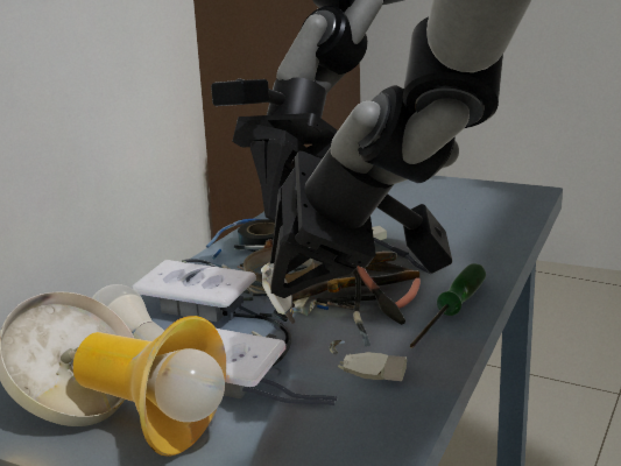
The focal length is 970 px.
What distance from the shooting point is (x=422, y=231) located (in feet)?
2.557

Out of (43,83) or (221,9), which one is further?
(221,9)

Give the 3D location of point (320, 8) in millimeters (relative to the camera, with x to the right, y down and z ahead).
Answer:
(11, -233, 1007)

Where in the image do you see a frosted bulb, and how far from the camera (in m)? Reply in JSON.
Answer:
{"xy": [177, 393], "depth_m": 0.778}

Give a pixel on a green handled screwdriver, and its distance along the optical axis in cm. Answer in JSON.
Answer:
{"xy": [453, 303], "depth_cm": 101.4}

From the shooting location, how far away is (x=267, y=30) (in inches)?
81.02

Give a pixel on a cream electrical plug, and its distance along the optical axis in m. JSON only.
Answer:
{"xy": [361, 362], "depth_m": 0.914}

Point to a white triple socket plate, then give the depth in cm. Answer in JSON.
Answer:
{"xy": [188, 280], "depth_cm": 105.4}

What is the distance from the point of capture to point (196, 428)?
83.7 cm

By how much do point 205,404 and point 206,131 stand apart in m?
1.134

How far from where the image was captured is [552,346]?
237.3 centimetres

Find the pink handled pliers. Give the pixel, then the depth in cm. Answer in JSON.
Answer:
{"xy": [392, 306], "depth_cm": 103.0}

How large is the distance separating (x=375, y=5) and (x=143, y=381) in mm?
465

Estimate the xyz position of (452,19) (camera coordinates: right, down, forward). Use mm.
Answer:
(85, -128, 579)

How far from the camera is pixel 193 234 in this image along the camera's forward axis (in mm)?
1576

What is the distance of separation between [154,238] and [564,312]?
139.7 centimetres

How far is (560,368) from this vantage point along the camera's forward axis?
2277 millimetres

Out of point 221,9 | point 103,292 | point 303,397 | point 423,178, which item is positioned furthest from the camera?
point 221,9

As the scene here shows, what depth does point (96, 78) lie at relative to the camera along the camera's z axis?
1.310m

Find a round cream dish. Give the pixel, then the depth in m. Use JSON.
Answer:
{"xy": [62, 359], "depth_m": 0.882}

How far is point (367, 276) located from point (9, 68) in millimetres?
504

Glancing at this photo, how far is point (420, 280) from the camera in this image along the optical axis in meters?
1.095
